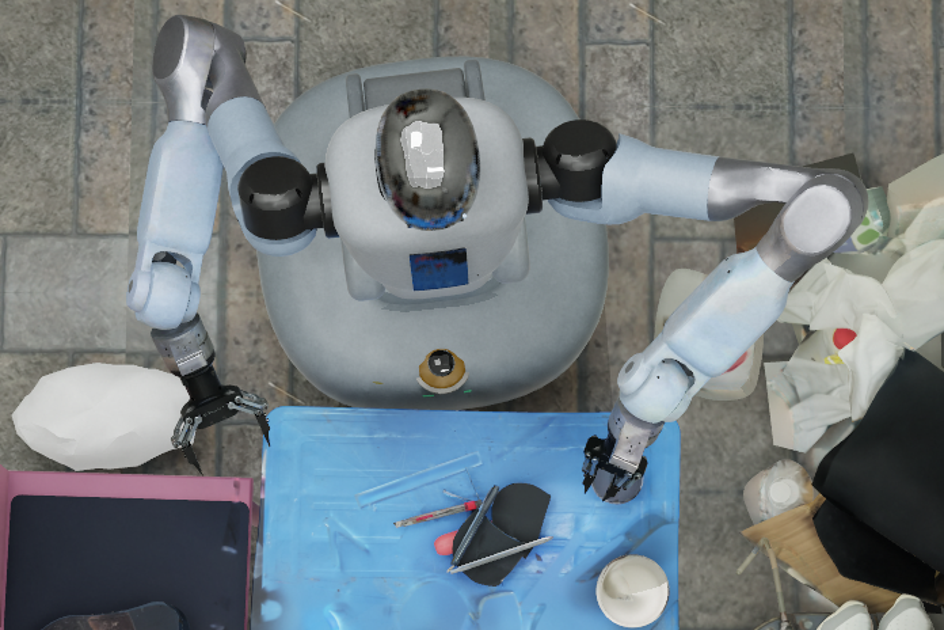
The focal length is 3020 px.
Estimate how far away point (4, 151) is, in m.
5.121
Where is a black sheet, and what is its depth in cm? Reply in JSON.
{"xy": [921, 497], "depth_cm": 469.9}
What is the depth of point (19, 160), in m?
5.119
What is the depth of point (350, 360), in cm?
480.8
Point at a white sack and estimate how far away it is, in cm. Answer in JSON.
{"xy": [115, 406], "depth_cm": 485.2}
